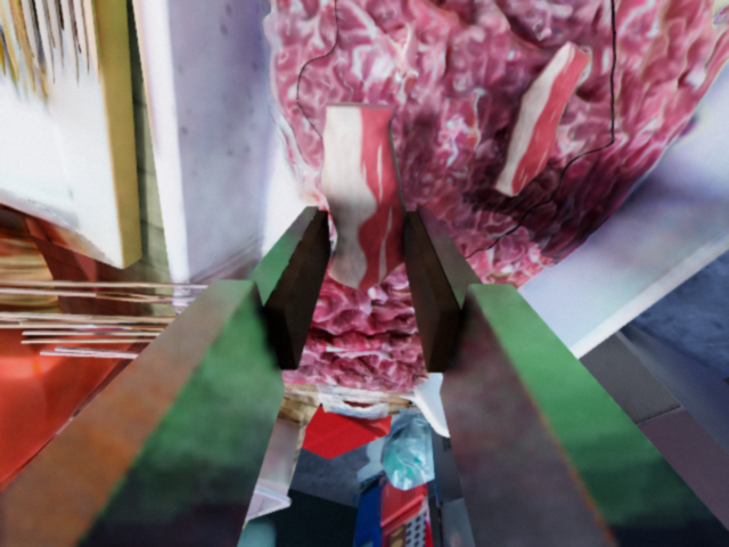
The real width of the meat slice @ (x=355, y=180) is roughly 0.02 m.
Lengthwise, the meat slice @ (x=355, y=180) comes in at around 0.05 m.
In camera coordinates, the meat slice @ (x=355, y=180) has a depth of 0.07 m.
